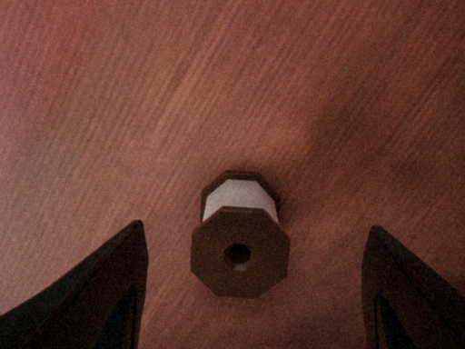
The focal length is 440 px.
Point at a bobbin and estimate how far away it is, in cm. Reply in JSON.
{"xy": [224, 244], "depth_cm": 11.2}
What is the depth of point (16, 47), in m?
0.129
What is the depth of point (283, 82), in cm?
13.1
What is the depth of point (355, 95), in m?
0.132
